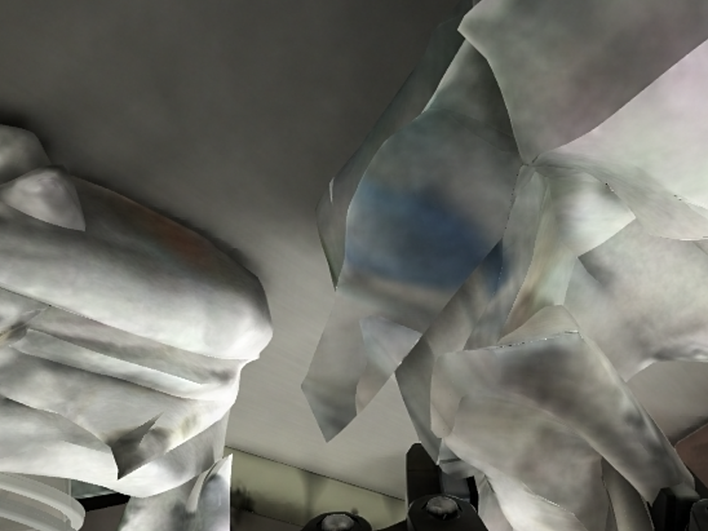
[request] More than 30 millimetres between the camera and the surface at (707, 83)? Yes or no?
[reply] yes
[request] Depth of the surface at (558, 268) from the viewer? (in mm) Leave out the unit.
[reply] 135
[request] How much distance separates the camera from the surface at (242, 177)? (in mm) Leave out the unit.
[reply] 204
